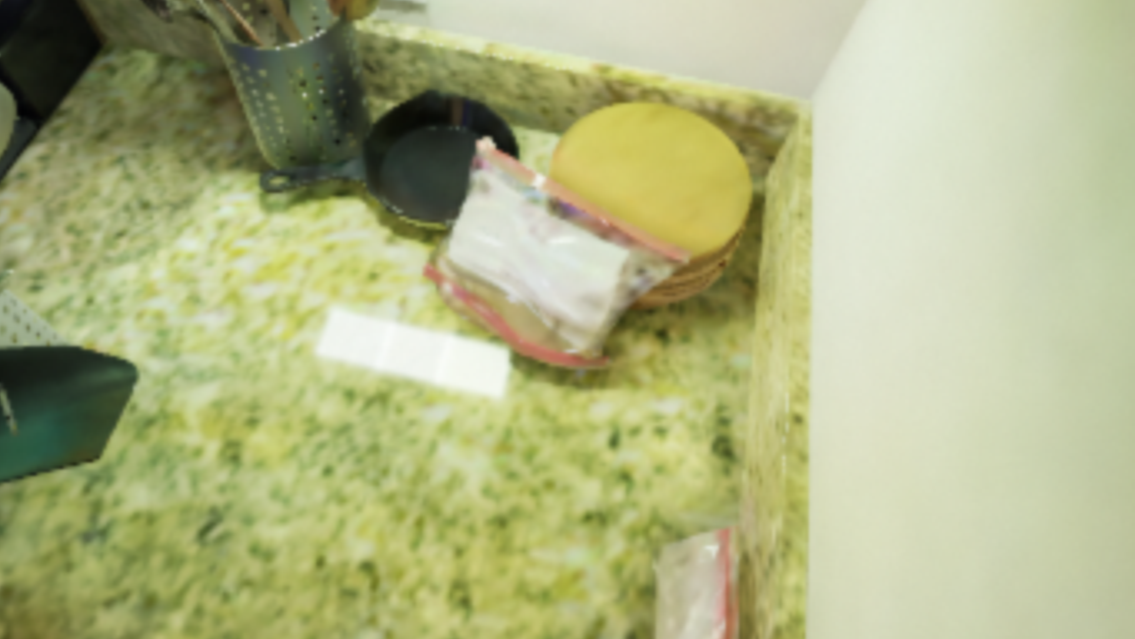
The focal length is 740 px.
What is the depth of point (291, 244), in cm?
71.1
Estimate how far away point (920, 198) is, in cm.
43.2
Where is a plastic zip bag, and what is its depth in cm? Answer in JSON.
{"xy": [710, 610], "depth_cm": 51.0}
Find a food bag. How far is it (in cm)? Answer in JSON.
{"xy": [560, 307], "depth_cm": 61.3}
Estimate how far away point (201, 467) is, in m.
0.597
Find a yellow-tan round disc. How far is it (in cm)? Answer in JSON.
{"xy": [644, 181], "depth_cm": 66.7}
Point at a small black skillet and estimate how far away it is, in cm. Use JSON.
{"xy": [424, 178], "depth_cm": 75.3}
